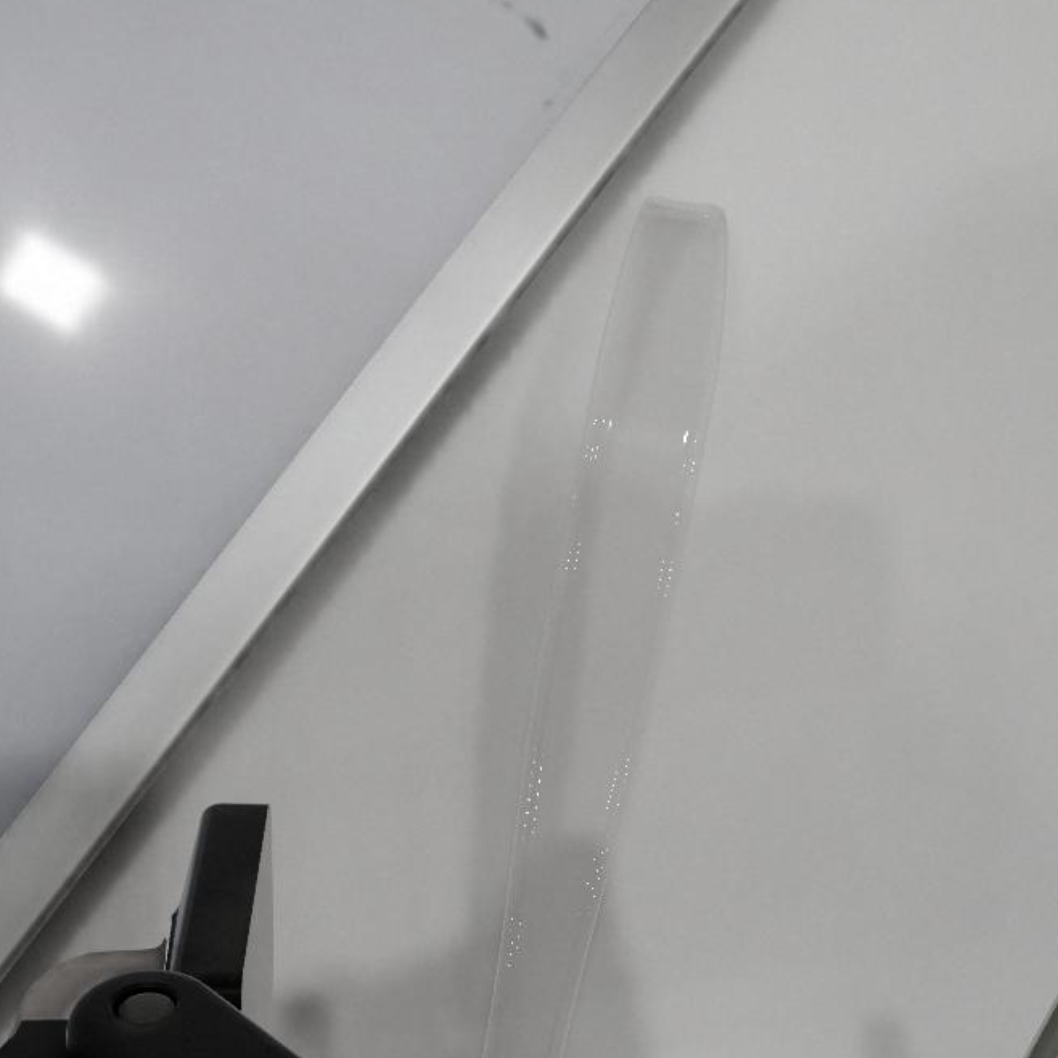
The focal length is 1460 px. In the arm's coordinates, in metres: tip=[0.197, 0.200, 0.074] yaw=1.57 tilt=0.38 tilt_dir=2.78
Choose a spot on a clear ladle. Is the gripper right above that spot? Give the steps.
Clear ladle: pixel (545, 907)
Spot straight below the gripper: (522, 798)
Offset right in the image ~ 0.004 m
Offset up in the image ~ -0.017 m
Image right, in the arm's axes = (cos(yaw), sin(yaw)) = (cos(1.57), sin(1.57)) = (0.001, 1.000)
Image up, in the arm's axes = (-sin(yaw), cos(yaw)) = (-1.000, 0.001)
Move = offset right * image right + offset up * image up = 0.004 * (0.001, 1.000) + (-0.017) * (-1.000, 0.001) = (0.017, 0.004) m
New position = tip + move = (0.197, 0.200) + (0.017, 0.004) = (0.214, 0.204) m
Length of the move = sqrt(0.017**2 + 0.004**2) = 0.017 m
Lined up (within 0.02 m)? 0.017 < 0.02, so yes
